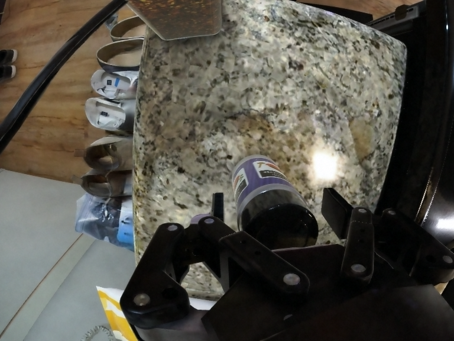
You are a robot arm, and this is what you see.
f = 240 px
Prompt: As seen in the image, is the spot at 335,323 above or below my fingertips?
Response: Below

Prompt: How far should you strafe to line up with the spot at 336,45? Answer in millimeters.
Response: 74 millimeters to the right

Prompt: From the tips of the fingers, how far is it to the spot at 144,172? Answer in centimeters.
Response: 12.9 centimeters

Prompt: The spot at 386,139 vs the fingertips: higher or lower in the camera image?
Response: Higher

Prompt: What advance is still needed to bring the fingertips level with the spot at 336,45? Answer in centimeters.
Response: 6.4 centimeters

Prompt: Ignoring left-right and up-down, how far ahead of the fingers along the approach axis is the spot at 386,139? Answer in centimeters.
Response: 6.3 centimeters

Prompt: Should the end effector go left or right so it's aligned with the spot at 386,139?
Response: Right

